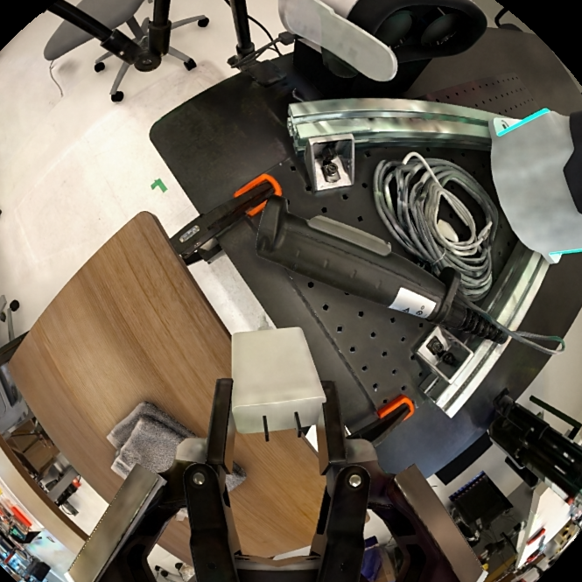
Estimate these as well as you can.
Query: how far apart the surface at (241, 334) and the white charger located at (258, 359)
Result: ~0.020m
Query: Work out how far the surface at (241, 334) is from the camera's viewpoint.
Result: ~0.126m
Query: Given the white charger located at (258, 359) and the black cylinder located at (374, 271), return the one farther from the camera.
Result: The black cylinder
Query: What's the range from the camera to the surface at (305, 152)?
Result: ~0.217m
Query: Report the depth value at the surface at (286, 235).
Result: ~0.192m
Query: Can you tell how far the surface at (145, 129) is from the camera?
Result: ~0.906m
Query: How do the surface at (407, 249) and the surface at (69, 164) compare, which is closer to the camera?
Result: The surface at (407, 249)
